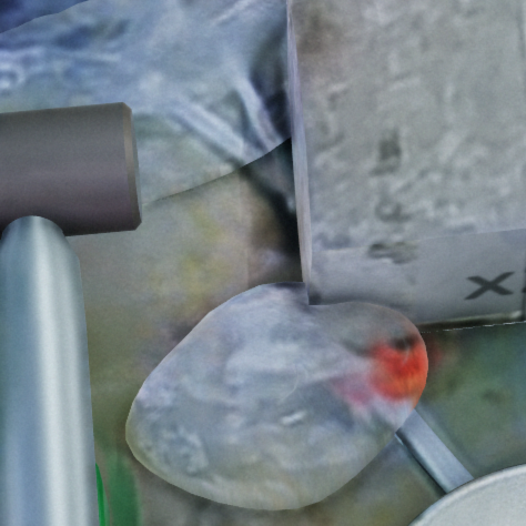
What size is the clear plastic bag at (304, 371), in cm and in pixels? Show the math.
Real size ≈ 7.5 cm
Opposite edges: (186, 490), (372, 304)
Size in pixels = √((372 - 186)² + (490 - 304)²) = 263 px
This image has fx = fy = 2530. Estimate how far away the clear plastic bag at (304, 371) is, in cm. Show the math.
Distance = focal length × real size / size in pixels = 2530 × 7.5 / 263 = 72.1 cm
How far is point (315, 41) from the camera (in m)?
0.720
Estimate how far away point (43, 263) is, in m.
0.408
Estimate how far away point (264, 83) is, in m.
0.777
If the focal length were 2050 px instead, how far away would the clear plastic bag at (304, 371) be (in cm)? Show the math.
Distance = focal length × real size / size in pixels = 2050 × 7.5 / 263 = 58.5 cm
